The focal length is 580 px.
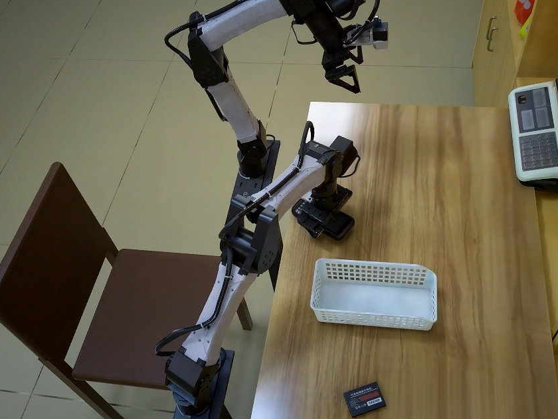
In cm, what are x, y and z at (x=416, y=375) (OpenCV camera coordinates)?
(27.8, 33.6, 117.3)

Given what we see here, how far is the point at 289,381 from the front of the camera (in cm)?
119.7

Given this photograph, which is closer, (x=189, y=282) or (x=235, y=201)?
(x=235, y=201)

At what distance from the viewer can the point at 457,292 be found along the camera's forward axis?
1.27 m

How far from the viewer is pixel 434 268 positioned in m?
1.32

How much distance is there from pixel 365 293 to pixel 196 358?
1.368ft

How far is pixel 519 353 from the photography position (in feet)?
3.85

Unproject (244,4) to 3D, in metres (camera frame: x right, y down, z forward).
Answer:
(-0.067, -0.400, 1.146)

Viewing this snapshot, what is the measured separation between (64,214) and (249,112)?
571mm

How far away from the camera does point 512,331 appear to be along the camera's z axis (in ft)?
3.95

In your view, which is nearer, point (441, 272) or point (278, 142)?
point (441, 272)

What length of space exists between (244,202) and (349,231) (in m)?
0.40

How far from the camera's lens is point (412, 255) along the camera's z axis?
1.34 metres

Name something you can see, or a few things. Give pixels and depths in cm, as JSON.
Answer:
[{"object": "black battery", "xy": [367, 399], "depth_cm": 114.7}, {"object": "white plastic basket", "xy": [418, 300], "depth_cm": 127.0}, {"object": "chair", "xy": [26, 278], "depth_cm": 139.8}]

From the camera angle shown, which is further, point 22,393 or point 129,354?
point 22,393

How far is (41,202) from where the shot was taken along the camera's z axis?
1442mm

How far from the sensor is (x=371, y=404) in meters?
1.14

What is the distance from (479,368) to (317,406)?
0.34 metres
